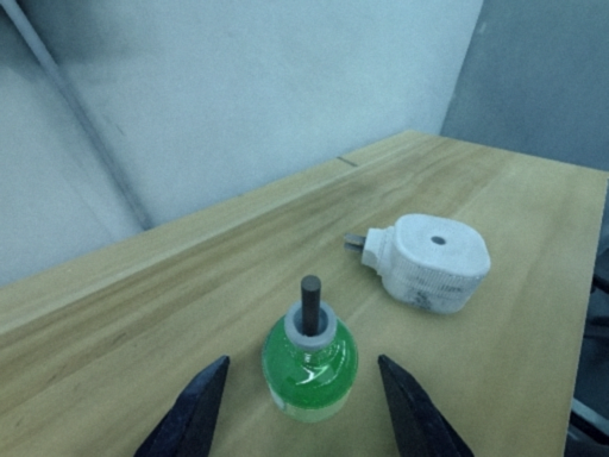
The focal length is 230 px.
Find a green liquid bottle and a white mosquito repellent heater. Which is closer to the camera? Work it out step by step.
Green liquid bottle: at (326, 362), depth ≈ 9.5 cm
White mosquito repellent heater: at (416, 244), depth ≈ 14.2 cm
Compare the depths: 9.5 < 14.2
Answer: green liquid bottle
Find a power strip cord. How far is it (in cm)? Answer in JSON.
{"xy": [27, 36], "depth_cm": 12.9}
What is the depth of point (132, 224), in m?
0.23
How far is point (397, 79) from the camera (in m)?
0.41
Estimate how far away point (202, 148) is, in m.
0.24
